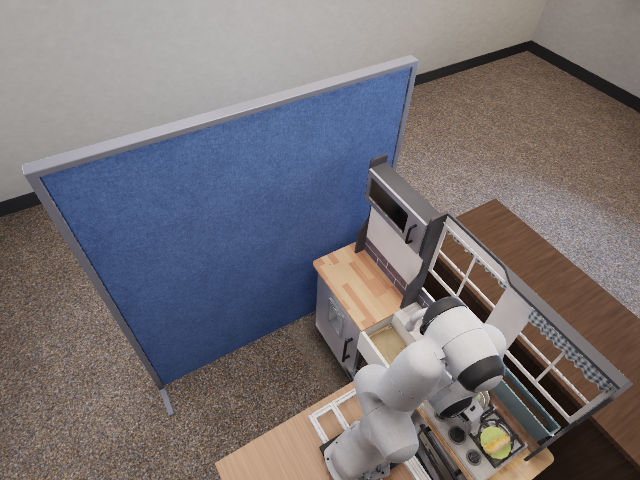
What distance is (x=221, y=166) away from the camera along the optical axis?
1.360 m

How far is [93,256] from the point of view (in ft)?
4.387

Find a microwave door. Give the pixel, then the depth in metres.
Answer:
(412, 221), 1.485 metres

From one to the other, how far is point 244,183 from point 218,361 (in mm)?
1102

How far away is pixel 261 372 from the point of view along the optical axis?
7.062 feet

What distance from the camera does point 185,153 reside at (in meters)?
1.260

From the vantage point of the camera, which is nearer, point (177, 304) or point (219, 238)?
point (219, 238)

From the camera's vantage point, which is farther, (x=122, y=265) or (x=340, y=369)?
(x=340, y=369)

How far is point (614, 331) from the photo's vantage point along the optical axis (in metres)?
1.586

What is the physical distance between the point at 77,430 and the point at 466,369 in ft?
5.977

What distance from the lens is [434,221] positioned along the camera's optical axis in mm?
1411

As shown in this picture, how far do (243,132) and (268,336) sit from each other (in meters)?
1.268

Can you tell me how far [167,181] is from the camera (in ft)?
4.241

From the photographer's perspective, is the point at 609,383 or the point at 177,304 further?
the point at 177,304

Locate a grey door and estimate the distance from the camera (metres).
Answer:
(337, 338), 2.042 metres

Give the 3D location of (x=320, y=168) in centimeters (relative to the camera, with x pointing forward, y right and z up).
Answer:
(160.4, 0.2, 26.1)

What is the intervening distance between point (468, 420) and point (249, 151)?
106.9cm

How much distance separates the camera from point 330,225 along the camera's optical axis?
188.4 cm

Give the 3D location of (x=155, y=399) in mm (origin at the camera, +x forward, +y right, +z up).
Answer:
(2051, -768, -744)
